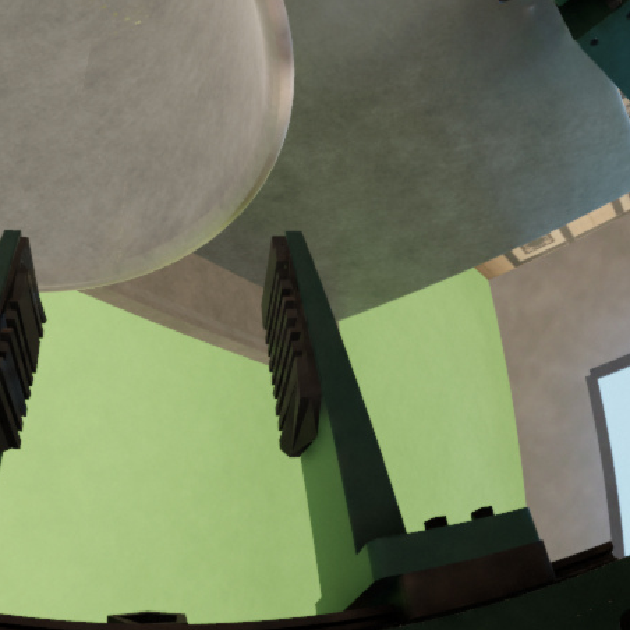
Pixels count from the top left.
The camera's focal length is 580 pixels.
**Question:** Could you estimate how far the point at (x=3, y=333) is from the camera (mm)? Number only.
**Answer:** 99

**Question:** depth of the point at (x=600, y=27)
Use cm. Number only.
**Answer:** 26.6

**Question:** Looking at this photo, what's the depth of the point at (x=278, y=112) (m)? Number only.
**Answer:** 0.221

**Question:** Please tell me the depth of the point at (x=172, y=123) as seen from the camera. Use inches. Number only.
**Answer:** 13.7

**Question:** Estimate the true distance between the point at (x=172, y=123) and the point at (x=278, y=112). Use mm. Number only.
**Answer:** 153

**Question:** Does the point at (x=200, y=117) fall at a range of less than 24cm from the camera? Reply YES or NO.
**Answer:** NO

